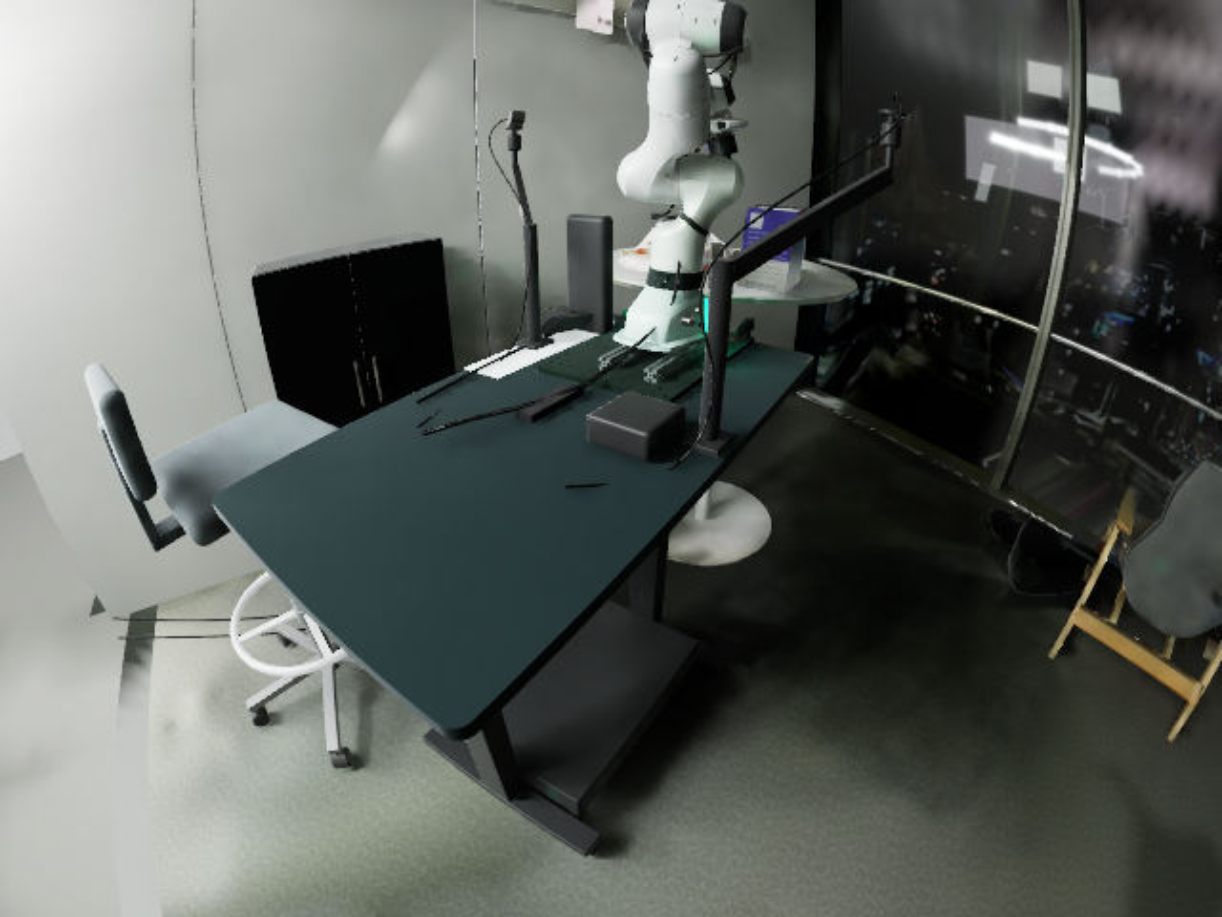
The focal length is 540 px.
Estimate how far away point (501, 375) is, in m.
1.058
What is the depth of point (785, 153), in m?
2.497
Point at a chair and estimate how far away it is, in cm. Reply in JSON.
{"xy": [182, 480], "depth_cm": 91.5}
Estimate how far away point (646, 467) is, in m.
0.761
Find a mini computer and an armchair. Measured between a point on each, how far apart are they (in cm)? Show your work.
Mini computer: pixel (650, 417), depth ≈ 78.4 cm
Armchair: pixel (1165, 558), depth ≈ 102.3 cm
Difference in the image plane ≈ 174.1 cm
Depth difference = 102.3 − 78.4 = 23.9 cm
Distance = √(difference in the image plane² + depth difference²) = √(174.1² + 23.9²) = 175.7 cm
